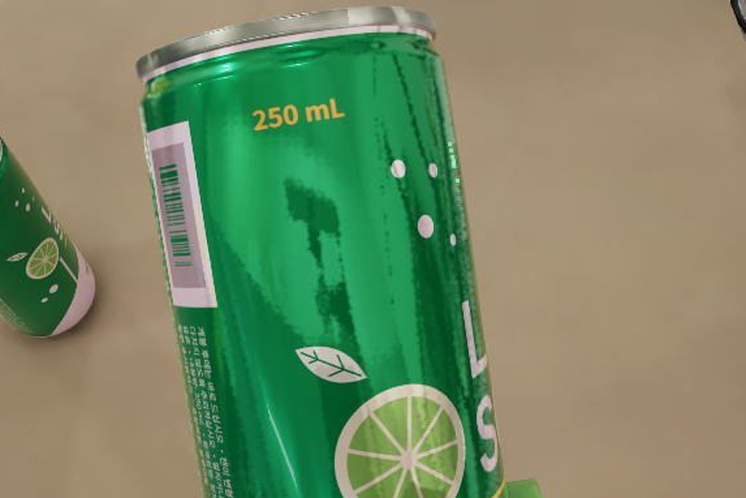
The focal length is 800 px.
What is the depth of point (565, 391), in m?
0.414
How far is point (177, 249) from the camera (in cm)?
12.3
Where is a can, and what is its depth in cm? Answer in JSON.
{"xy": [330, 106], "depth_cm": 11.2}
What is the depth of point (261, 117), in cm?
11.2
